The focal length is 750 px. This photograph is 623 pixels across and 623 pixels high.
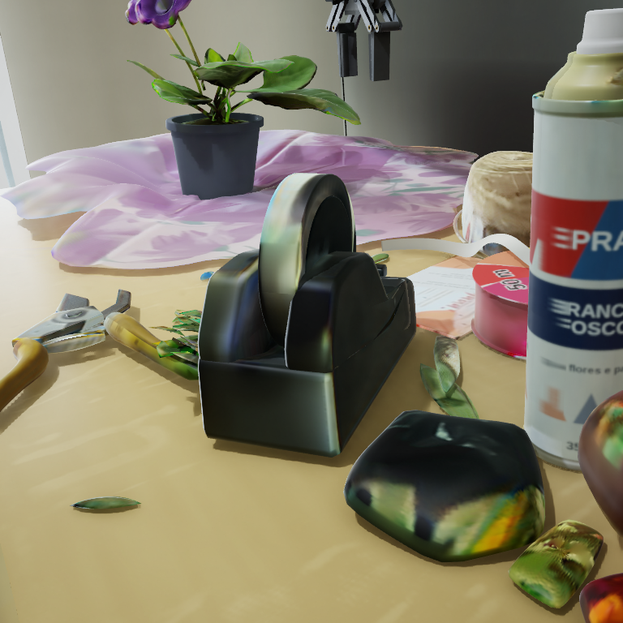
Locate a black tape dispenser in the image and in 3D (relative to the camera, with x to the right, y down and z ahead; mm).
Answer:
(247,382), at (-34, 37, 391)

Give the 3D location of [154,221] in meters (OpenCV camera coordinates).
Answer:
(-0.172, -0.098, 0.824)

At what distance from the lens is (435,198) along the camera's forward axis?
867 millimetres

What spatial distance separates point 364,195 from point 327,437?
1.861 feet

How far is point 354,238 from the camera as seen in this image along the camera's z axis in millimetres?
462

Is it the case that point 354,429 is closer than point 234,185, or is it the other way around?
point 354,429

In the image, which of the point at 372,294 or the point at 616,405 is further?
the point at 372,294

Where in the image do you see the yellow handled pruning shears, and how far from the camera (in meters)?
[30,353], 0.502 meters

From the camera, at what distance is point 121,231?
78.3 cm

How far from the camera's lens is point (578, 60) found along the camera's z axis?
317mm

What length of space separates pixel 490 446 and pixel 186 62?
2.418 ft

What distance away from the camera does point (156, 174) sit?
3.529ft

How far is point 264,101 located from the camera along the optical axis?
92.1 centimetres

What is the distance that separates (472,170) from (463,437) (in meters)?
0.355

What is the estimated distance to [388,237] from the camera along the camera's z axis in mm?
737

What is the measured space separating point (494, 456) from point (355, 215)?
510 mm

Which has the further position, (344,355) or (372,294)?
(372,294)

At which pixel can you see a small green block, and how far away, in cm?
(552, 560), 30.1 cm

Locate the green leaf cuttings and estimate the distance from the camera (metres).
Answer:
[178,349], 0.451 metres

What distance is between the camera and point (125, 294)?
61.5 centimetres

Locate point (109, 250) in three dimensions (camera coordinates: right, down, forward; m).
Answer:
(-0.203, -0.061, 0.754)

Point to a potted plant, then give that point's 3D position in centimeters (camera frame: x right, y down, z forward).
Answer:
[212,170], at (-12.7, -17.9, 95.8)
